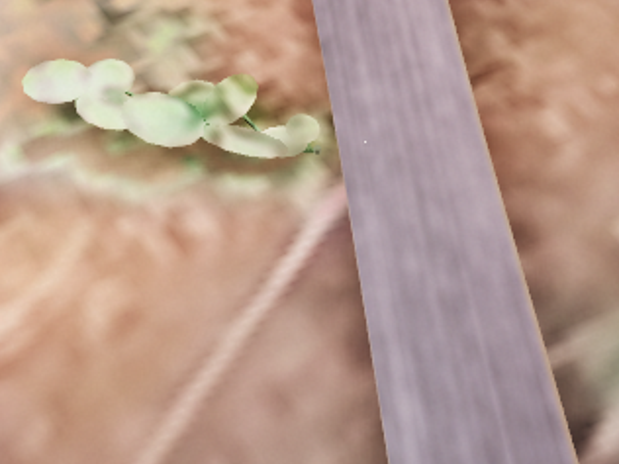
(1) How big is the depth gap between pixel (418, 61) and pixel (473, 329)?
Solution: about 4.6 cm
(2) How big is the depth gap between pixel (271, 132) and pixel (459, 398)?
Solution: about 5.1 cm
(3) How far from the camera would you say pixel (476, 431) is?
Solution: about 21.9 cm
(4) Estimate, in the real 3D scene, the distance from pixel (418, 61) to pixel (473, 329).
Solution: about 6.5 cm
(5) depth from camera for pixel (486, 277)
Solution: about 24.1 cm
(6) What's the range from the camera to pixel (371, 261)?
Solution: about 24.6 cm
